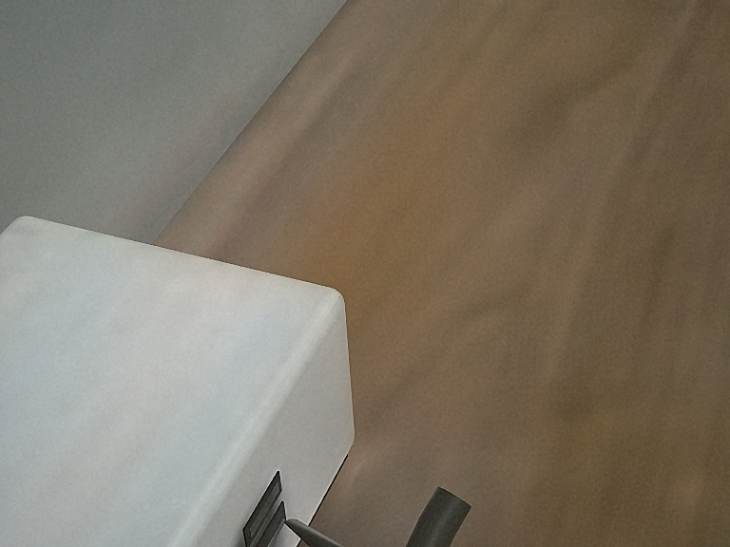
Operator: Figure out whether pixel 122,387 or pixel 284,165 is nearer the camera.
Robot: That's pixel 122,387.
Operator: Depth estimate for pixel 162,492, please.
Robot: Close to 7.4 in.
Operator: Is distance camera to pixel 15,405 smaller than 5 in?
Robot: No.
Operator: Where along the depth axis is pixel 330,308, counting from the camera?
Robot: I'd say 8.6 in.
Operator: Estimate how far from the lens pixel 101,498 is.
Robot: About 7.4 in.
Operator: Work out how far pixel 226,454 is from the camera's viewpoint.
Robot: That's 7.6 in.
